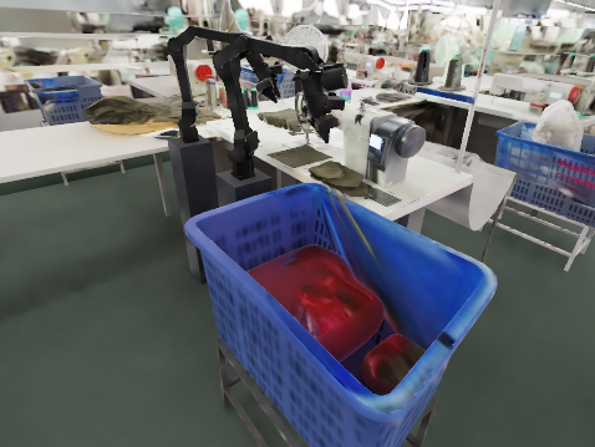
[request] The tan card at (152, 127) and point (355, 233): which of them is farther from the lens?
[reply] The tan card at (152, 127) is further away.
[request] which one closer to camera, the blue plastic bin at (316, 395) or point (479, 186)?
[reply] The blue plastic bin at (316, 395) is closer.
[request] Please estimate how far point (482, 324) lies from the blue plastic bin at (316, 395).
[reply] Close to 1.26 meters.
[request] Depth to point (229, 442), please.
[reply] 1.18 meters or so.
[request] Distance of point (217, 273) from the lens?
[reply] Depth: 0.91 meters.
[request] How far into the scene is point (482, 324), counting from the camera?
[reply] Approximately 1.62 meters.
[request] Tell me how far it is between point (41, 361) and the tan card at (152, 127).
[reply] I'd say 1.11 meters.
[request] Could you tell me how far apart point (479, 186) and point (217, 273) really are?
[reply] 1.29 meters or so.
